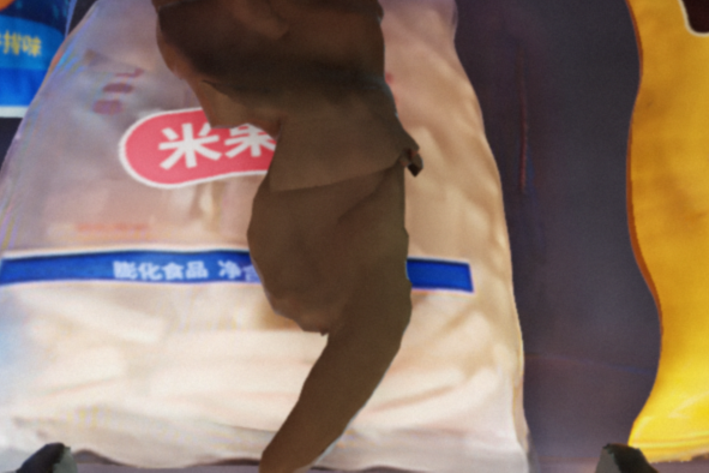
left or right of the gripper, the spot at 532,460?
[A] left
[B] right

[B]

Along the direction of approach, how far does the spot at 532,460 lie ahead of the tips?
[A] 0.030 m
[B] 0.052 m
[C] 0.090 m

[B]

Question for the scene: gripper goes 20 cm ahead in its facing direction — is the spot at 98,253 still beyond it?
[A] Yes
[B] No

[B]

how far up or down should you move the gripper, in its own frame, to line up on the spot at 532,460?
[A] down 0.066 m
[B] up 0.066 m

[A]

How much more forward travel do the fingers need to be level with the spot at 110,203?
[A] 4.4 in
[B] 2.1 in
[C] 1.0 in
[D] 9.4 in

[A]

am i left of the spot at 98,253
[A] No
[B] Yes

[A]

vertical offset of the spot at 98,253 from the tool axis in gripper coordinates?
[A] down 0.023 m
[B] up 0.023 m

[A]

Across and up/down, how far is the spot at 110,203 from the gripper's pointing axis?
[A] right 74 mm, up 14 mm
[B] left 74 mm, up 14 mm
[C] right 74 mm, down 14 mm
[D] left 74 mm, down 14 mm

[D]

